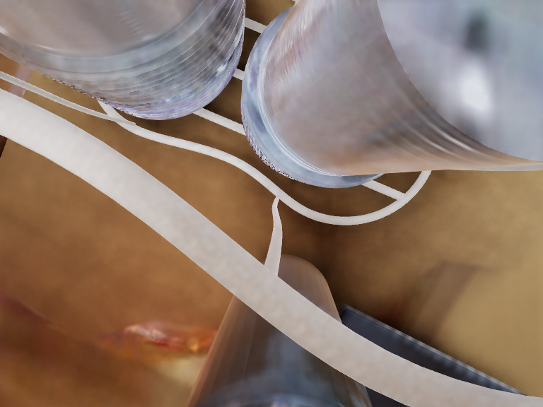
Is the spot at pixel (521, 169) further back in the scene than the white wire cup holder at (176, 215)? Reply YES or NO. YES.
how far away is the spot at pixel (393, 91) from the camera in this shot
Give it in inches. 2.2 in.
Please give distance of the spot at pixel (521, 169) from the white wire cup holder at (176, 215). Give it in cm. 11.1 cm.
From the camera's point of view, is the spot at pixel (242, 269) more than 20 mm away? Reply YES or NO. YES.
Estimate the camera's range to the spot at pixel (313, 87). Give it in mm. 82 mm.
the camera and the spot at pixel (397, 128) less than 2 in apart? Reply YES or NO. NO.
